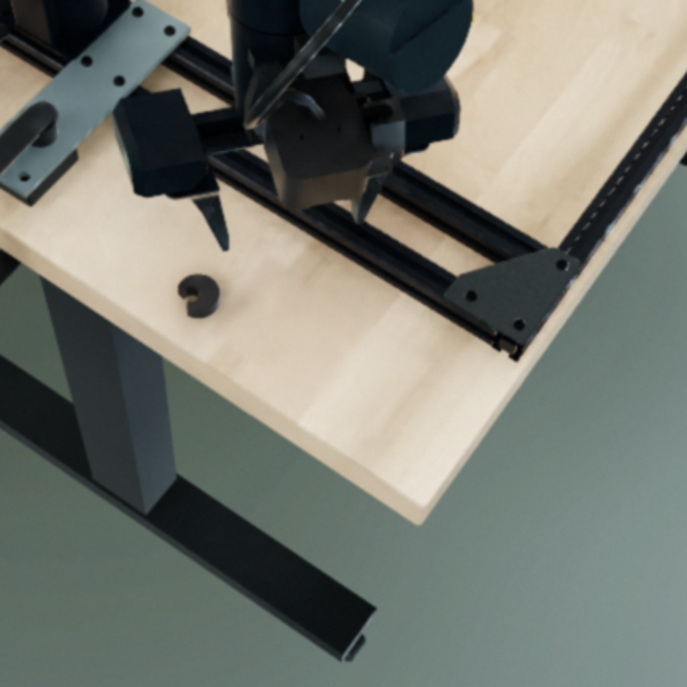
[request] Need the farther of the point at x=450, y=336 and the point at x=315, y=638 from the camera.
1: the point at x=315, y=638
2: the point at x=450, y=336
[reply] 1: the point at x=315, y=638
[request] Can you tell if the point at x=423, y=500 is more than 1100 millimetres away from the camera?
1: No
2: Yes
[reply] 1: No
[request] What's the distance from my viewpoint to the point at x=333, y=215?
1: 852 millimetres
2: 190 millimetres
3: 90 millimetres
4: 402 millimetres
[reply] 1: 852 millimetres
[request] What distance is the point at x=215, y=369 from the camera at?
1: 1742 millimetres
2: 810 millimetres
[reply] 2: 810 millimetres
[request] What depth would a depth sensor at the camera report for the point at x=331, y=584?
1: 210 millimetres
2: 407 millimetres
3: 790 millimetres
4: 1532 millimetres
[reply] 4: 1532 millimetres
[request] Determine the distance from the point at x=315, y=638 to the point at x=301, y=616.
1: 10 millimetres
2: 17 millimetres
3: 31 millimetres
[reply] 3: 31 millimetres
